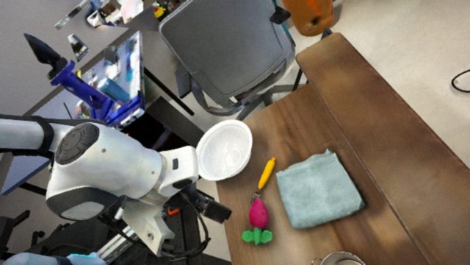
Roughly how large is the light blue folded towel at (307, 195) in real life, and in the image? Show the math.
Actual span ≈ 17.5 cm
Opposite edges: (284, 207), (349, 176)
Span in pixels = √((349 − 284)² + (207 − 176)²) = 72 px
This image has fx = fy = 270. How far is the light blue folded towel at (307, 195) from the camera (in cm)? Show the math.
Distance = focal length × actual span ÷ span in pixels = 270 × 17.5 ÷ 72 = 65.6 cm
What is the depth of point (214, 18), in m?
1.092
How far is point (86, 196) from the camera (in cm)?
40.1
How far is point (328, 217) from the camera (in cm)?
63.7
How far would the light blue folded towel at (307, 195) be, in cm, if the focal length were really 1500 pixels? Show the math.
Distance = focal length × actual span ÷ span in pixels = 1500 × 17.5 ÷ 72 = 364.6 cm
